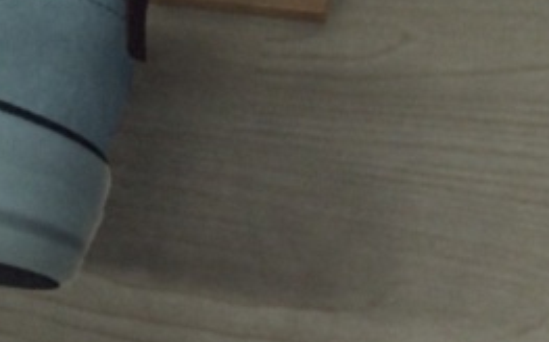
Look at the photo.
[request] What's the camera depth reading for the surface at x=46, y=86 in centimeters? Roughly is fine.
[reply] Roughly 24 cm.
[request] Quick sanity check: the surface at x=28, y=255 more than 12 cm out from the camera? Write 1 for yes and 0 for no.
[reply] 1
[request] how far apart the surface at x=130, y=23 and the surface at x=84, y=101
Measure in centimeters. Roughly is fine.
[reply] 2 cm
[request] How far away does the surface at x=130, y=23 sit from the point where this was shot in centimeters? Roughly is fine.
[reply] Looks like 25 cm.
[request] Is the separation between the surface at x=38, y=38 and the camera under 15 cm? Write 1 for yes and 0 for no.
[reply] 0
[request] Depth reading at the surface at x=90, y=23 in centimeters? Roughly is fine.
[reply] It's roughly 24 cm from the lens.
[request] Estimate the distance from the camera to the surface at x=84, y=101. Measure in centimeters. Roughly is fine.
[reply] 24 cm, roughly.
[request] How far do you reckon the surface at x=28, y=255 is from the surface at x=90, y=23 in centimeters? Roughly is fine.
[reply] Somewhere around 5 cm.
